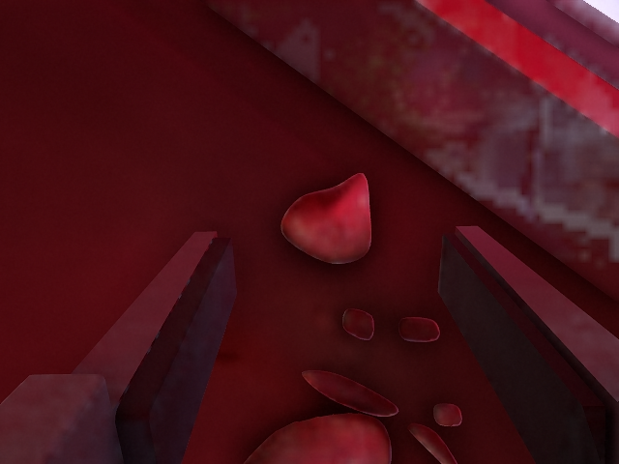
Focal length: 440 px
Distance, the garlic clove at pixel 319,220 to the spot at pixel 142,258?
I'd say 4.8 cm.
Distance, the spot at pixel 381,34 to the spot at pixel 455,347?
I'd say 7.4 cm.
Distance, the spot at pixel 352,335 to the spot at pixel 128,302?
I'd say 5.7 cm.
